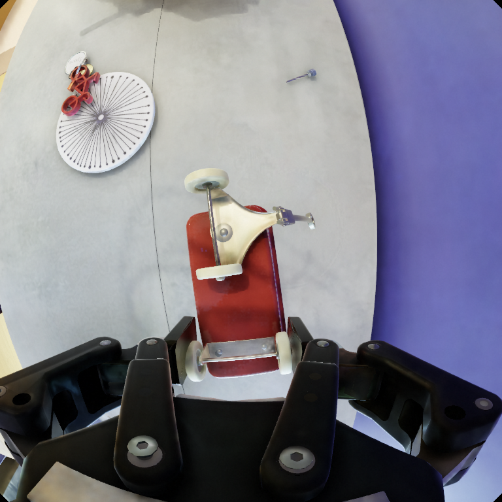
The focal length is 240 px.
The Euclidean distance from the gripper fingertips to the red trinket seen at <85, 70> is 26.9cm.
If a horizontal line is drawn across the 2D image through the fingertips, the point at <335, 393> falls below it.
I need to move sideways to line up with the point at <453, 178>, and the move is 17.2cm right.
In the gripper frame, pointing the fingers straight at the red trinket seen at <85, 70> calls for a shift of 15.4cm left and 22.0cm up.
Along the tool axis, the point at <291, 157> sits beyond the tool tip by 8.3cm.
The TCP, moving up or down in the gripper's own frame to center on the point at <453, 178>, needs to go 10.6cm up.
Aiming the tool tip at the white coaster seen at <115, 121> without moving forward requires 11.5cm left and 16.0cm up.
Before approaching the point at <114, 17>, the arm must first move 15.2cm left and 31.6cm up.
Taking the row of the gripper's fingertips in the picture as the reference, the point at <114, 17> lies above it.
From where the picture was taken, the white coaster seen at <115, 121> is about 16.8cm away.
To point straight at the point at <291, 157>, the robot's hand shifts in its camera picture up.
